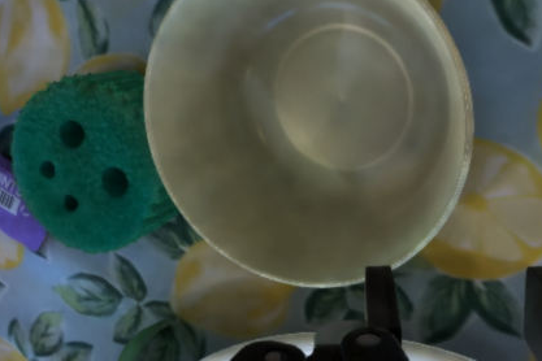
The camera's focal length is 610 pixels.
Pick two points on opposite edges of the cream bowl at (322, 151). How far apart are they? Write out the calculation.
Actual size ≈ 14.5 cm
Edge pixels: (144, 116), (472, 116)
Size in pixels = 472 - 144 = 328 px
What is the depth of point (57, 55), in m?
0.363
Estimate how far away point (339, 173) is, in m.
0.314
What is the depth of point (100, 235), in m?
0.333
